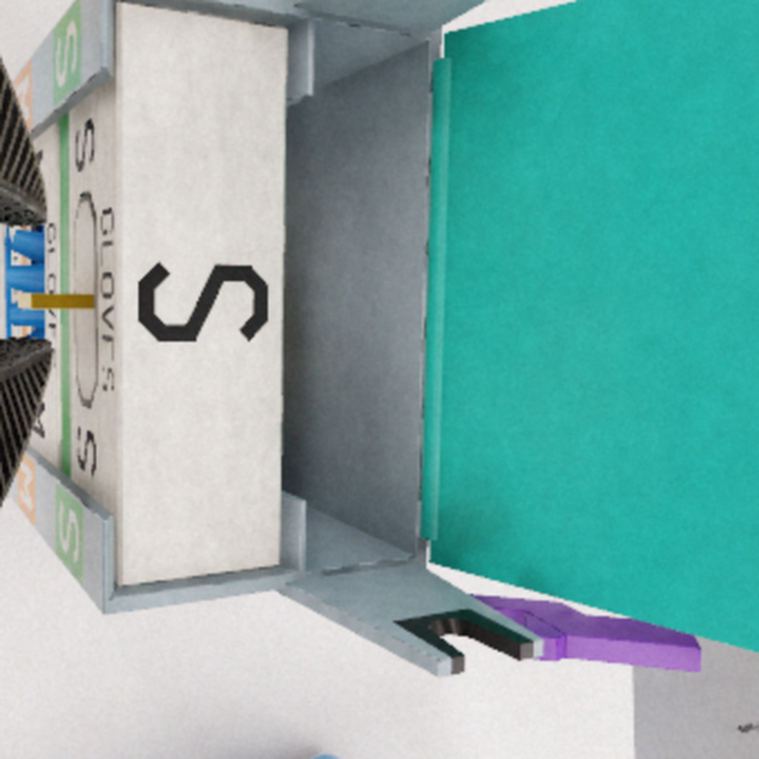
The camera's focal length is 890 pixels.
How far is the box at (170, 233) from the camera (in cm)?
21.6
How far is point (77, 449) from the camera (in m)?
0.255
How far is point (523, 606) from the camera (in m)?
0.232
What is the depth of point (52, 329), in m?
0.280
